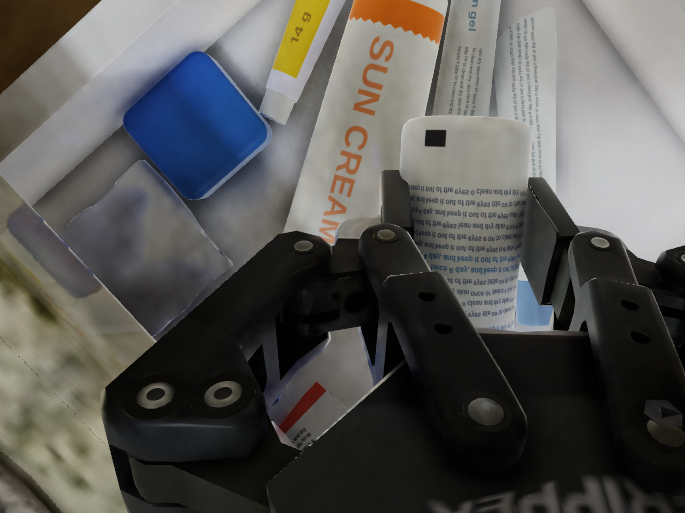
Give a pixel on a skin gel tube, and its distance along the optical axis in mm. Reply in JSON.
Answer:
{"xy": [478, 49], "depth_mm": 218}

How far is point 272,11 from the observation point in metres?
0.230

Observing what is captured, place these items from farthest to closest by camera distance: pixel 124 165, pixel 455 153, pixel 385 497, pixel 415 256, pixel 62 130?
pixel 124 165 → pixel 62 130 → pixel 455 153 → pixel 415 256 → pixel 385 497

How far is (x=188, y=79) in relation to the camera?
22.1 centimetres

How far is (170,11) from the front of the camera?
0.608 feet

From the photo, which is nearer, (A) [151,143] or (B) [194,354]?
(B) [194,354]

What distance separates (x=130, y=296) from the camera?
0.807 ft

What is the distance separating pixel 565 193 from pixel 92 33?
0.189m

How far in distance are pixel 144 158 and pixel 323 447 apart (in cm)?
19.4

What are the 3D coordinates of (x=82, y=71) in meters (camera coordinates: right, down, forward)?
(-0.085, -0.061, 0.188)

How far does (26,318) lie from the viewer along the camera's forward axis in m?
0.130

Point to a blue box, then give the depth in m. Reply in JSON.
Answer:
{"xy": [211, 119], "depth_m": 0.223}

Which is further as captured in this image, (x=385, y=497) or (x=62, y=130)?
(x=62, y=130)

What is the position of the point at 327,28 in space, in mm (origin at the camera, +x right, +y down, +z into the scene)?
(-6, -92, 224)

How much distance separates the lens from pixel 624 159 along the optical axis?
23.1 cm

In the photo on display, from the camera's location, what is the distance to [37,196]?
0.799 feet

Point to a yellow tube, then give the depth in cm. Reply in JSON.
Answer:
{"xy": [302, 32], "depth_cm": 22.2}

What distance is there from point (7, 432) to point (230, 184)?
0.439 feet

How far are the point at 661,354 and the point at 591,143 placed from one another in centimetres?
16.9

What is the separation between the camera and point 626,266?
116 millimetres
